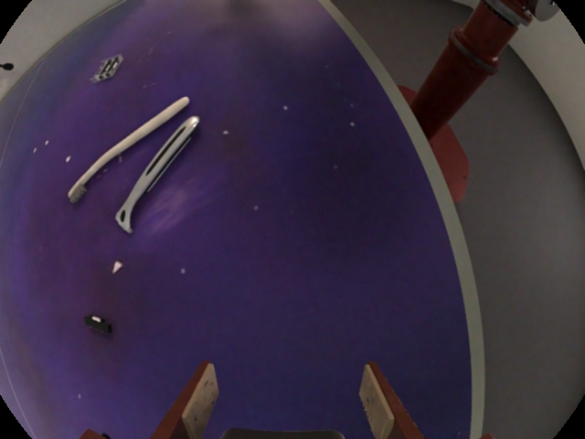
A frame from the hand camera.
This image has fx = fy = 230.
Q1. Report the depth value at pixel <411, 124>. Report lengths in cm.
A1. 21.1

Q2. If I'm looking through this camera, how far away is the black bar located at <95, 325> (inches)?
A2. 6.3

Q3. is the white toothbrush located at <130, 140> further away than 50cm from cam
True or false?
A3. false

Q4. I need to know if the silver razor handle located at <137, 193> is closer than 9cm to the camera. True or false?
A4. false

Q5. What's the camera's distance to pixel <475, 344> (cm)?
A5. 16.2

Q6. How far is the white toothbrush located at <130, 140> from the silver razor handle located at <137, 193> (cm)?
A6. 7.0

